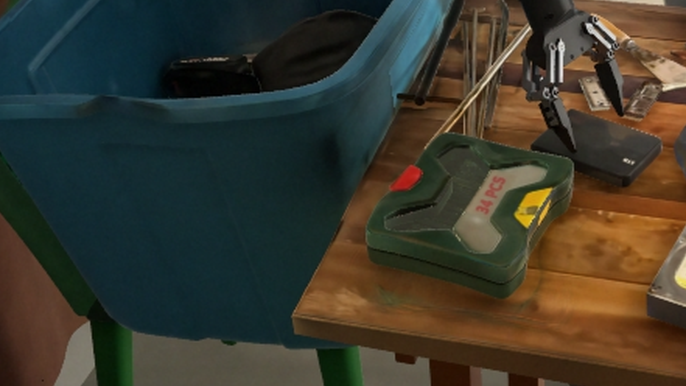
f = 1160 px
- The green tool case — depth? Answer in a sentence.
- The image puts the green tool case at a depth of 1084mm.
- Edge to edge, how wide is the green tool case? Answer in a sentence.
- The span of the green tool case from edge to edge is 150mm.
